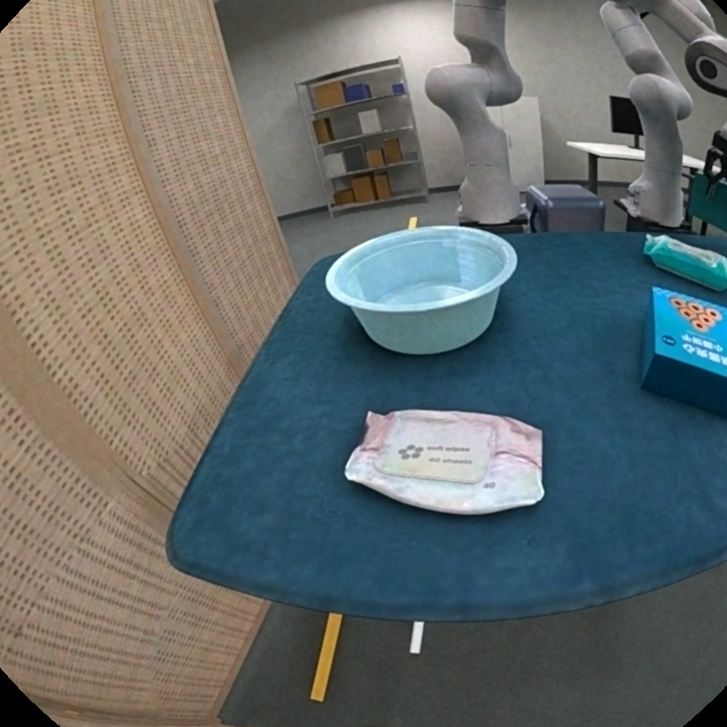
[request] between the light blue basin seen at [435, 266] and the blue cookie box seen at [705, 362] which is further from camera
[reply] The light blue basin.
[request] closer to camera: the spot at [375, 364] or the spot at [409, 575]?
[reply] The spot at [409, 575].
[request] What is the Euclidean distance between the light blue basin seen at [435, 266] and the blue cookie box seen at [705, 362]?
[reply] 42.4 cm.
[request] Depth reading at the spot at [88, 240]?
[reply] 43.9 cm.
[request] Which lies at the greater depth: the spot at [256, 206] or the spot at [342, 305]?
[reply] The spot at [256, 206].
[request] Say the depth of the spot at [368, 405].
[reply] 37.9 cm.
